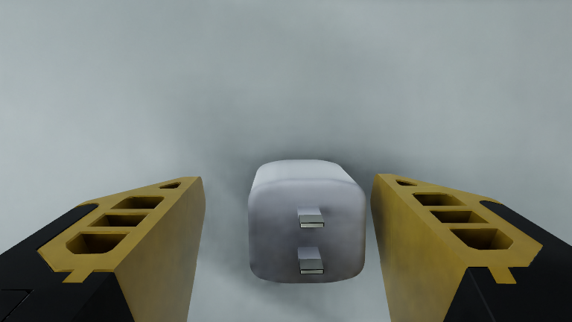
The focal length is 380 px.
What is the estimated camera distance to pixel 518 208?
15.9 centimetres

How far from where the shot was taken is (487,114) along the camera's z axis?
0.153 m

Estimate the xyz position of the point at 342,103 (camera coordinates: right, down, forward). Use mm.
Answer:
(22, -23, 152)

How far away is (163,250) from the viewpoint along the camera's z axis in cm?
9.3

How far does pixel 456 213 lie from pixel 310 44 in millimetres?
86

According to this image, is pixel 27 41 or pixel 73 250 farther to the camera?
pixel 27 41

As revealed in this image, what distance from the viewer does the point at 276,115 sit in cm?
15.2

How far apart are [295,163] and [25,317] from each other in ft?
0.323

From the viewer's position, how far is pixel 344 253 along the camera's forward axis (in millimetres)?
116

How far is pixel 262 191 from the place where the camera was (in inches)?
4.42

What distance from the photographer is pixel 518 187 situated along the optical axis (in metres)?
0.158

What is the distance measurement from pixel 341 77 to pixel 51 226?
109 mm

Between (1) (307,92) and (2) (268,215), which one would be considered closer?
(2) (268,215)

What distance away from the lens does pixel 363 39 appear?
0.148m

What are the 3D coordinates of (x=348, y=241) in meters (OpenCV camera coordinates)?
(0.019, 0.024, 0.115)

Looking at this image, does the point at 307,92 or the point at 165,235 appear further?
the point at 307,92

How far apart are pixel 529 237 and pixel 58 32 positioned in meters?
0.167
